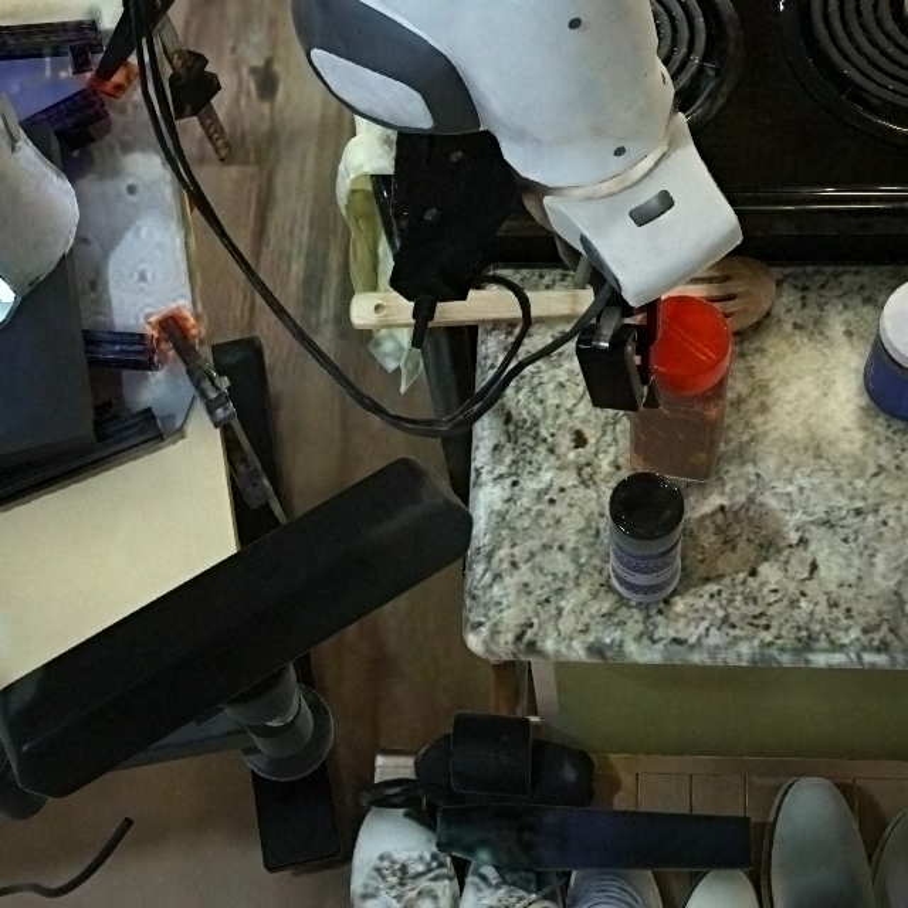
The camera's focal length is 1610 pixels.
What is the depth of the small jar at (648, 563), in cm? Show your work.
Physical size ≈ 4.4 cm
Opposite edges: (610, 562), (680, 565)
Size in the image = √((680 - 610)² + (565 - 562)²) = 70 px
Depth = focal length · physical size / size in the image = 1610 · 4.4 / 70 = 101.2 cm
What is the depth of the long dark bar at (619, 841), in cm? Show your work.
Physical size ≈ 25.1 cm
Opposite edges: (437, 833), (751, 847)
Size in the image = √((751 - 437)² + (847 - 833)²) = 314 px
Depth = focal length · physical size / size in the image = 1610 · 25.1 / 314 = 128.7 cm
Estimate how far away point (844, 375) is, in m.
1.095
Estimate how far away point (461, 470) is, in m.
1.501
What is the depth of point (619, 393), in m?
0.879
